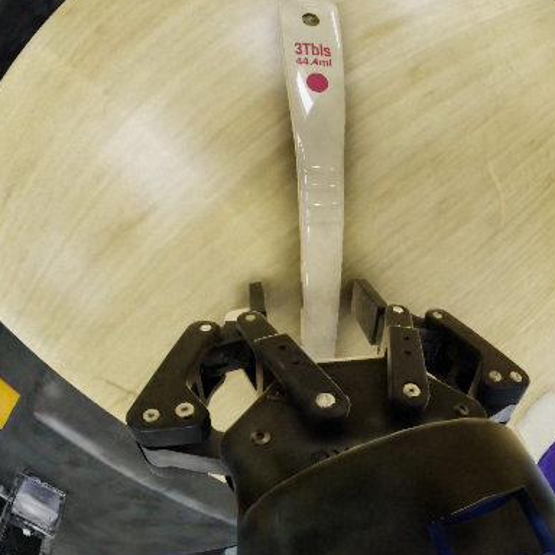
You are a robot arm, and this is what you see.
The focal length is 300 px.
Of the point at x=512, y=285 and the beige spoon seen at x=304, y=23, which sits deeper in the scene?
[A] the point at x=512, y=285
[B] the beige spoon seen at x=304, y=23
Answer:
[A]
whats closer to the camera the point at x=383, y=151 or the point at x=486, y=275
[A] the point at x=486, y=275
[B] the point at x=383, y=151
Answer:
[B]
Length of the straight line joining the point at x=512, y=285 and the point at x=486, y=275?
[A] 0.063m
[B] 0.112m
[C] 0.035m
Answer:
[C]
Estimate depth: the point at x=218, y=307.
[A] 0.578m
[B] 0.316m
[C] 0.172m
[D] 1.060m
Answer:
[C]
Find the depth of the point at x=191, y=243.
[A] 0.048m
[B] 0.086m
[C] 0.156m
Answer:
[C]
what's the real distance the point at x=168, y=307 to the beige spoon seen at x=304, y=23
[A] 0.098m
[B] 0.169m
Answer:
[B]
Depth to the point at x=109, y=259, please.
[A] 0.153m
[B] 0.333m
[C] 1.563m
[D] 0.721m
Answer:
[A]
